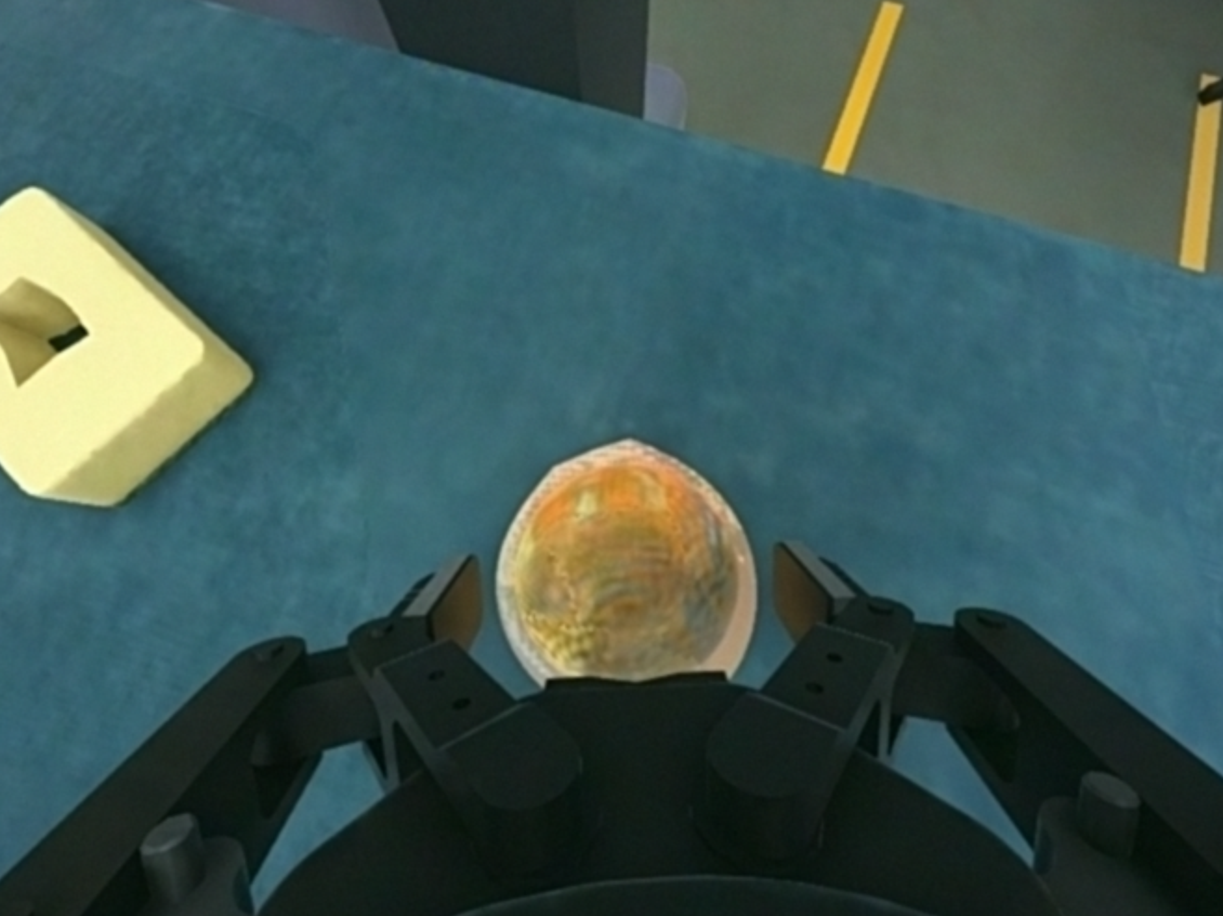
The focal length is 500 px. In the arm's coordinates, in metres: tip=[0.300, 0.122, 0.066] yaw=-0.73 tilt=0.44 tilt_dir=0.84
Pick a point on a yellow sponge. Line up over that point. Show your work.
Yellow sponge: at (10, 327)
Going straight down, the gripper lands at: (626, 572)
Gap right in the picture ≈ -0.226 m
Gap up in the picture ≈ 0.097 m
Picture right, in the arm's axes = (cos(yaw), sin(yaw)) = (cos(-0.73), sin(-0.73)) = (0.745, -0.667)
Picture up, in the arm's axes = (-sin(yaw), cos(yaw)) = (0.667, 0.745)
Move = gap right × picture right + gap up × picture up = -0.226 × (0.745, -0.667) + 0.097 × (0.667, 0.745) = (-0.104, 0.223) m
Goal = tip + move = (0.300, 0.122) + (-0.104, 0.223) = (0.196, 0.345) m
Length of the move = √((-0.104)² + 0.223²) = 0.246 m
Lined up before the move (within 0.02 m)? 0.246 ≥ 0.02, so no
